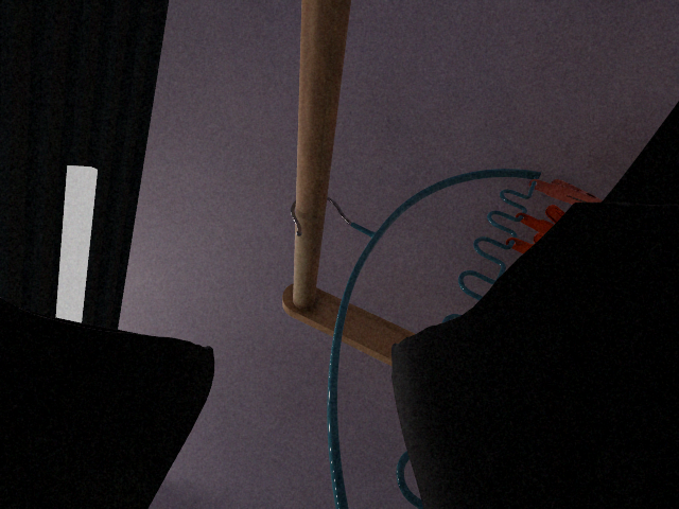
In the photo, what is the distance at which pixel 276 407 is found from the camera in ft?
2.06

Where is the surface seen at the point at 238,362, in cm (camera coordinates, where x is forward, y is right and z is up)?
(63.7, -20.2, -21.5)

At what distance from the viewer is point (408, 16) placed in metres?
0.43

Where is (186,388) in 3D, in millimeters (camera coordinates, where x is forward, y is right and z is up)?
(85, -41, -36)

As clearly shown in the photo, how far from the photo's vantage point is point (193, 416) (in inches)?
3.50

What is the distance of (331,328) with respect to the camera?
0.38 m

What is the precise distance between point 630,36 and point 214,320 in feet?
2.45

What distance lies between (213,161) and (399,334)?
17.25 inches

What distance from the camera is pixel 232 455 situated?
2.260ft

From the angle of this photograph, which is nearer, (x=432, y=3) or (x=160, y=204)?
(x=432, y=3)

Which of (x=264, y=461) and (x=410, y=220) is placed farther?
(x=264, y=461)

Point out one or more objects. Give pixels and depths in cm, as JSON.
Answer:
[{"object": "blue hanger", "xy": [566, 191], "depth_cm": 35.6}, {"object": "wooden garment rack", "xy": [315, 66], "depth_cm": 18.9}]

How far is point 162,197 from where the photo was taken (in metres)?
0.62

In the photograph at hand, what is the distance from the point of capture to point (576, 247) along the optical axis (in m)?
0.03

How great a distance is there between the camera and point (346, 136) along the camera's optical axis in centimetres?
48.8

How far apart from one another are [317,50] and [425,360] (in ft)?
0.60

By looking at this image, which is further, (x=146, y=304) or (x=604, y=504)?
(x=146, y=304)

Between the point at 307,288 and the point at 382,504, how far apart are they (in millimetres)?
495
